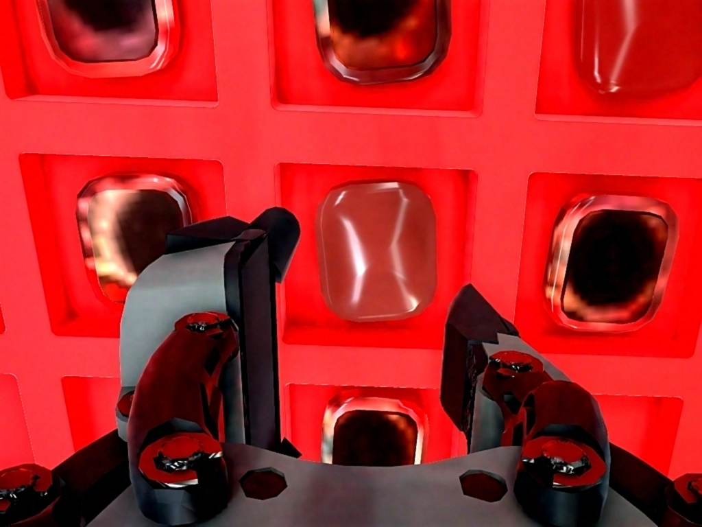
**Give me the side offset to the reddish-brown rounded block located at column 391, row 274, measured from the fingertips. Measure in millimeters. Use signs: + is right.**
+7

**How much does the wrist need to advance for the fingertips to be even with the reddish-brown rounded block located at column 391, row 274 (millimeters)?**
16

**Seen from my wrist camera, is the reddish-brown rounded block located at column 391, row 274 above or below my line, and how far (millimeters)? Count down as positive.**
-5

